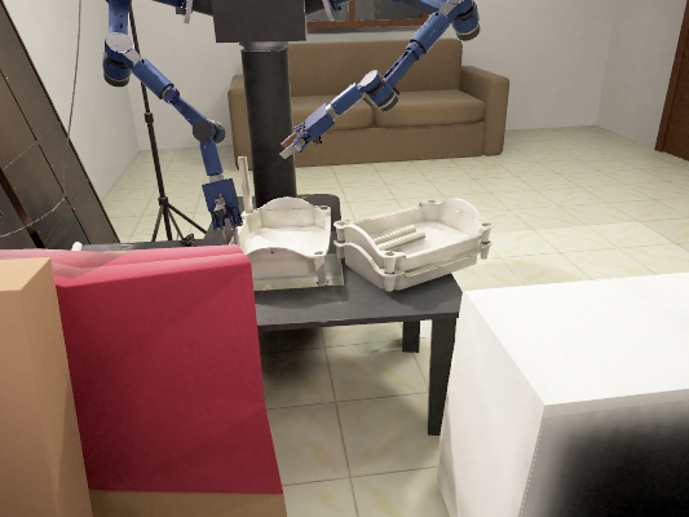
Between the white tray at (449, 228) and the spot at pixel (665, 374), the object deeper in the scene is the white tray at (449, 228).
The distance between the camera and the black tripod stand at (164, 199) comes out to 2.30 m.
By my estimate, the off-white hollow tube at (243, 159) is 1.71 m from the camera.
The camera sees the spot at pixel (38, 367) at a depth of 0.95 m.
Between the spot at pixel (385, 215) and the spot at pixel (494, 290), the nearer to the camera turns out to be the spot at pixel (494, 290).
As for the spot at pixel (25, 401) and the spot at pixel (413, 318), the farther away is the spot at pixel (413, 318).
